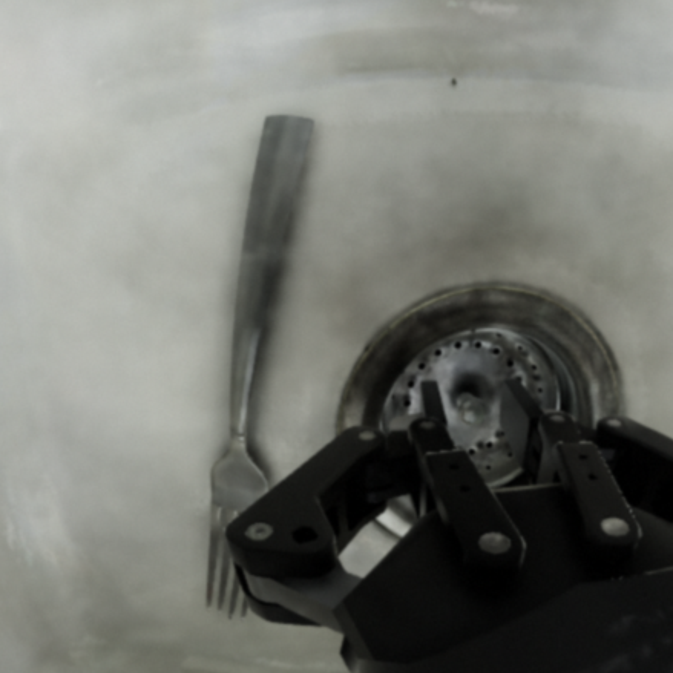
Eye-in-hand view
Operator: Depth reading at the fork @ [269, 204]?
Robot: 5.4 inches
Operator: Need the closer of the spot at pixel [549, 396] and the spot at pixel [492, 160] to the camera.
Robot: the spot at pixel [492, 160]
Operator: Of the spot at pixel [499, 315] and the spot at pixel [120, 518], which lies nearer to the camera?
Robot: the spot at pixel [499, 315]
Operator: the depth at the spot at pixel [106, 31]?
Robot: 4.6 inches
Operator: Tell me if the spot at pixel [365, 537] is beyond 4 inches from the camera. True or false?
Robot: true
Operator: Estimate the distance from the camera to the spot at pixel [219, 334].
Robot: 6.0 inches
